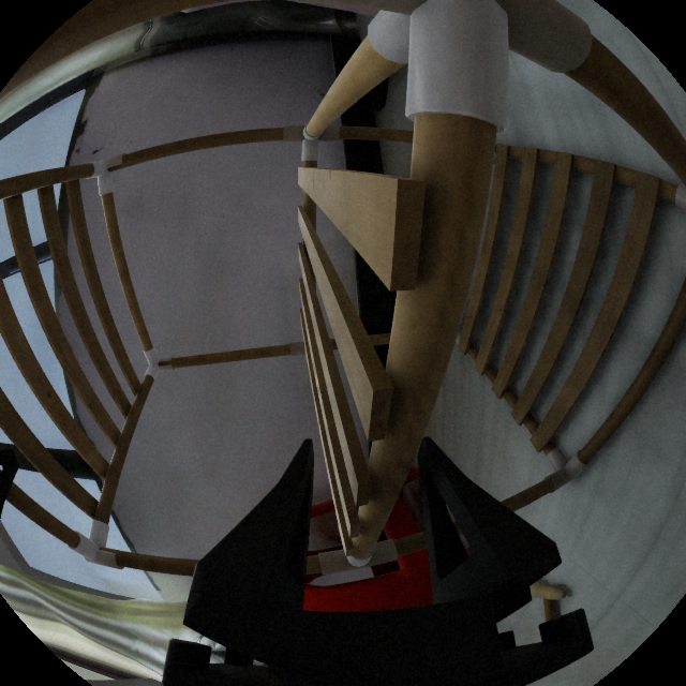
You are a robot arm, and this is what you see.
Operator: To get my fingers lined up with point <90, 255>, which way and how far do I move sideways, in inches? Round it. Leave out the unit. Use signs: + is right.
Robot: -13
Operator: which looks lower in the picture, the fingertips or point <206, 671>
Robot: Point <206, 671>
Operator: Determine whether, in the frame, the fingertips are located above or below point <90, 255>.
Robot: Below
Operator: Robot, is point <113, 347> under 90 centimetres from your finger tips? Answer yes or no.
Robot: Yes
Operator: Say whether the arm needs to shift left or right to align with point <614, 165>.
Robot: right
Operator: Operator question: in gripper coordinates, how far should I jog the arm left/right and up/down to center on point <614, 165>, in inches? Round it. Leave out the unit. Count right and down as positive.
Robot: (9, -6)
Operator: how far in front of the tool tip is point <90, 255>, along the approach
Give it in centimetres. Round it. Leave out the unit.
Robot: 19
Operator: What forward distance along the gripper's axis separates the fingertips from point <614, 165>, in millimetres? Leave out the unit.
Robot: 123
